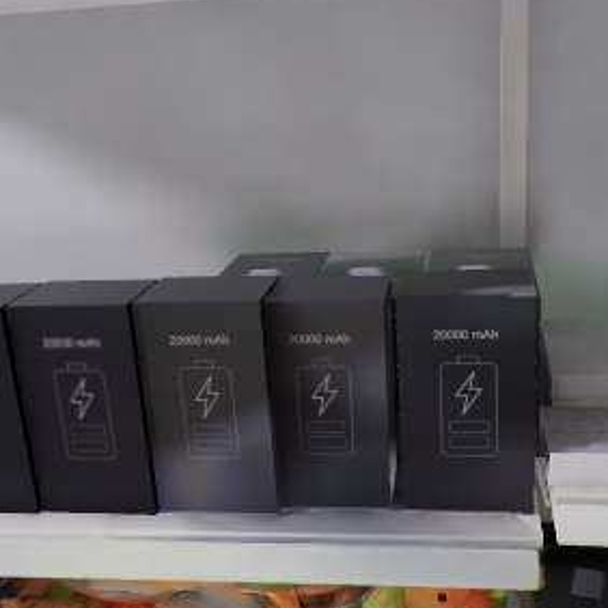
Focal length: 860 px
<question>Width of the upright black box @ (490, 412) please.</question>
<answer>9.7 centimetres</answer>
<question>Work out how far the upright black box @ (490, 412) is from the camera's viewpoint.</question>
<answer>62.7 centimetres</answer>
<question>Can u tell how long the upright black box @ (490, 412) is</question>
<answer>18.6 centimetres</answer>
